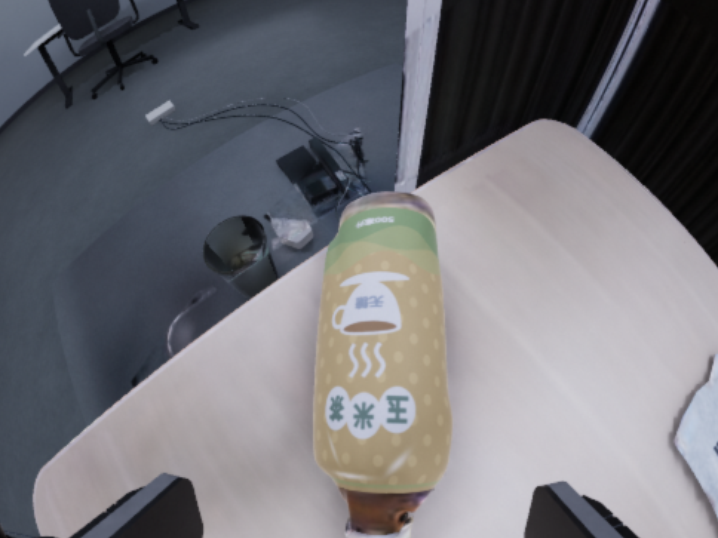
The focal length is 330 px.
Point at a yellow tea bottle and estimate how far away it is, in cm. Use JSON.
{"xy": [365, 399], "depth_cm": 13.4}
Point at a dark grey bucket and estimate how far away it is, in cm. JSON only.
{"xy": [241, 249], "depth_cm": 92.6}
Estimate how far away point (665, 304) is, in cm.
21.9
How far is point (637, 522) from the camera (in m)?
0.14
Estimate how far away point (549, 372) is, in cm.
19.8
